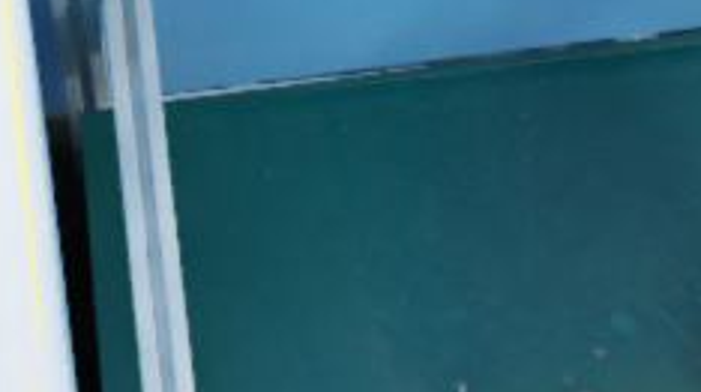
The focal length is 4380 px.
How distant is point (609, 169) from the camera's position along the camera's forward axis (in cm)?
281.3

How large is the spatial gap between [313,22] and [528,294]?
290 mm

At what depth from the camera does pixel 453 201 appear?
2800mm

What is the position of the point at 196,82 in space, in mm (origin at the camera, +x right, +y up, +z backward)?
(-104, 77, -2950)

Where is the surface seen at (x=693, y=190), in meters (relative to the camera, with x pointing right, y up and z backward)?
(0.219, 0.004, -2.795)

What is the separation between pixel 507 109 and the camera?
2.856 meters

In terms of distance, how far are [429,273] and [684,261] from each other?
160mm

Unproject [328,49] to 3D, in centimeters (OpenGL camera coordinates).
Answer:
(-1.5, 9.9, -294.3)

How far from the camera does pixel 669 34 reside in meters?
2.985

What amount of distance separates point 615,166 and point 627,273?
9.5 cm

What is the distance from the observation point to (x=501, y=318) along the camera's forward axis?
272.7 cm

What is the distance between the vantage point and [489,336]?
2.717 meters

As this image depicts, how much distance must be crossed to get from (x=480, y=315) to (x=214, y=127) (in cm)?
24.5

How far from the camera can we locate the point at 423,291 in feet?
9.011

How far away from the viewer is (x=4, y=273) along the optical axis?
1.758 meters

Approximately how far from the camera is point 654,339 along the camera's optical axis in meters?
2.708
